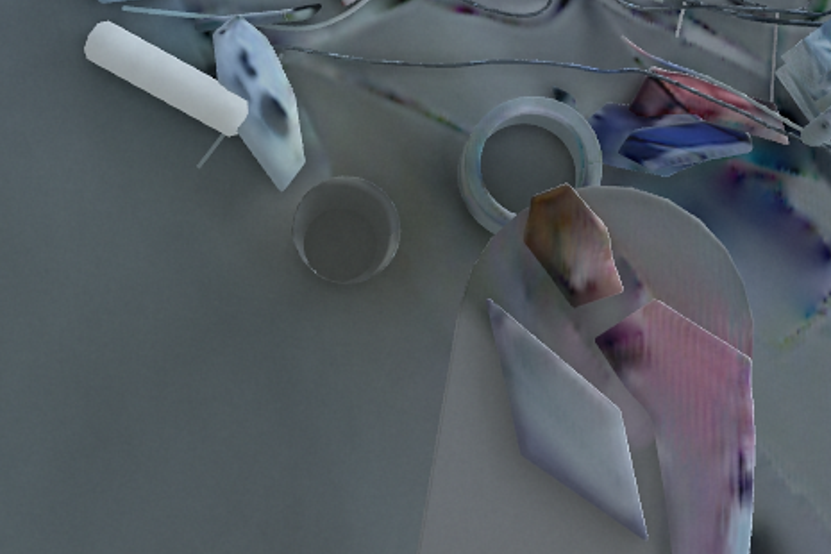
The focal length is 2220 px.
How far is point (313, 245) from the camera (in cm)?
163.1
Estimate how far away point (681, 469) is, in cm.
147.5
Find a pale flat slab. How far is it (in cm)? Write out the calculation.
Position in the image: (549, 401)
Opposite edges: (531, 462), (594, 387)
Apparent size = sqrt((594 - 531)**2 + (462 - 387)**2) = 98 px
Physical size ~ 6.5 cm
Distance = focal length * physical size / apparent size = 2220 * 6.5 / 98 = 147.2 cm
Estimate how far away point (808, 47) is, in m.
1.591
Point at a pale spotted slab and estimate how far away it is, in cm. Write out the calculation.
Position in the image: (233, 108)
Opposite edges: (186, 114), (248, 23)
Apparent size = sqrt((248 - 186)**2 + (114 - 23)**2) = 110 px
Physical size ~ 8.1 cm
Distance = focal length * physical size / apparent size = 2220 * 8.1 / 110 = 163.5 cm
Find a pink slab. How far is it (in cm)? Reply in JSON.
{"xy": [688, 411], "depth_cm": 147.9}
